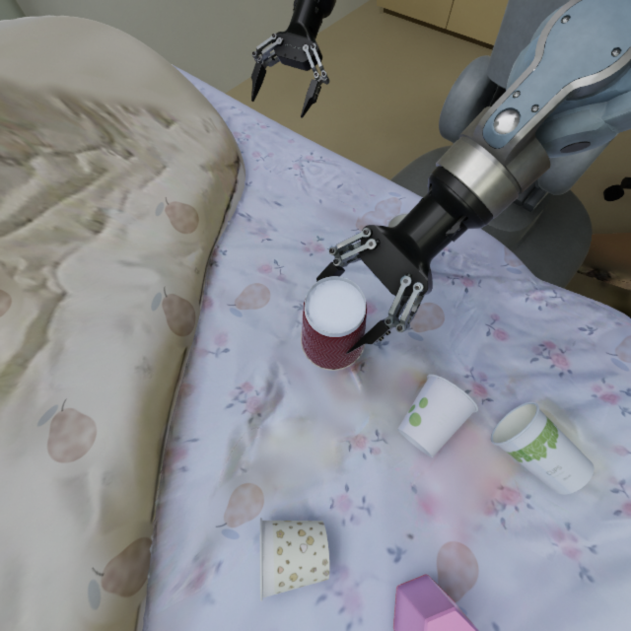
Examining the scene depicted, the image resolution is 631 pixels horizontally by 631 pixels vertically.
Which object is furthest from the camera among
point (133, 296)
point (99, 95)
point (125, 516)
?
point (99, 95)

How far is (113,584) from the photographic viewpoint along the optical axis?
323 millimetres

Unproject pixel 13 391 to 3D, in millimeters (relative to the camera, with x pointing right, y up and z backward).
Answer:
(-359, -91, -386)

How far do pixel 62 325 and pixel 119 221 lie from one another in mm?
171

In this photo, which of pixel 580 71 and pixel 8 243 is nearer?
pixel 580 71

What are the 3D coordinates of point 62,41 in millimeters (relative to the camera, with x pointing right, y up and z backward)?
(-486, 526, -626)

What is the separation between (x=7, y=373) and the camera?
0.399 meters

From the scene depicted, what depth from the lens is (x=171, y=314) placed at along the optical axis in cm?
44.5

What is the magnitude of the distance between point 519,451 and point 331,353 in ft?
0.804

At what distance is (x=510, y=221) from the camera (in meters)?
0.759

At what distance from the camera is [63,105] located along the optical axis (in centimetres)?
55.0

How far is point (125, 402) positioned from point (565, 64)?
1.638ft

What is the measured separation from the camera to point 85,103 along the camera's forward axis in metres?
0.561

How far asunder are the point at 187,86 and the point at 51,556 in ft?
2.386

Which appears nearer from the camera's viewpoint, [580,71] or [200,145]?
[580,71]

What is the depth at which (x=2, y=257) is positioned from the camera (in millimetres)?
455

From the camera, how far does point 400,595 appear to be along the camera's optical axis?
0.344 m
